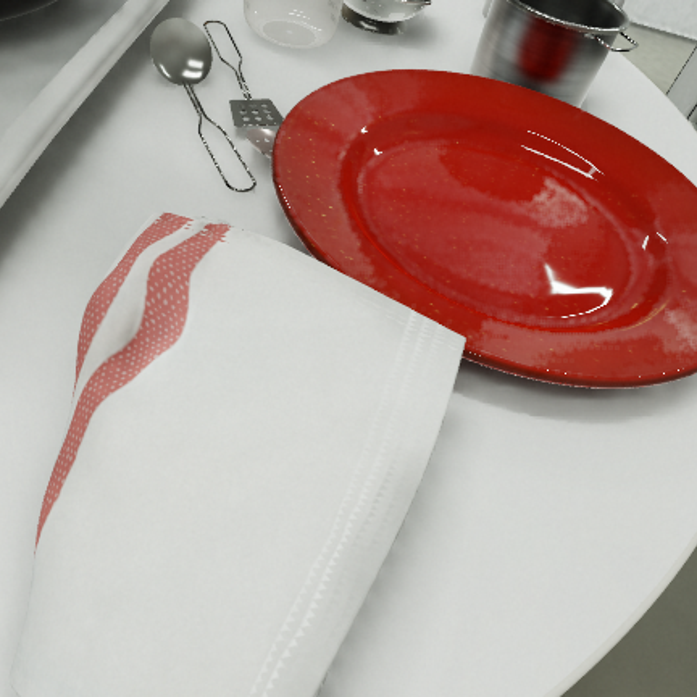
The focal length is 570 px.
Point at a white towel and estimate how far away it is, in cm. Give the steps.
Pixel: (278, 434)
Edge pixels: (61, 444), (404, 519)
Size in the image = sqrt((404 - 61)^2 + (519 - 444)^2) = 351 px
Physical size: about 9.9 cm
Depth = focal length * physical size / size in the image = 570 * 9.9 / 351 = 16.1 cm
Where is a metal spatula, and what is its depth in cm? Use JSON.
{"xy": [237, 118], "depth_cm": 32.3}
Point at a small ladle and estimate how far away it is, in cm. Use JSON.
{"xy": [194, 58], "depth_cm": 34.8}
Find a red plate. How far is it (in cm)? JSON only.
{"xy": [473, 160], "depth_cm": 35.2}
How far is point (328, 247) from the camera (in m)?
0.243
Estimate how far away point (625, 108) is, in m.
0.458
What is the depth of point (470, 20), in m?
0.516
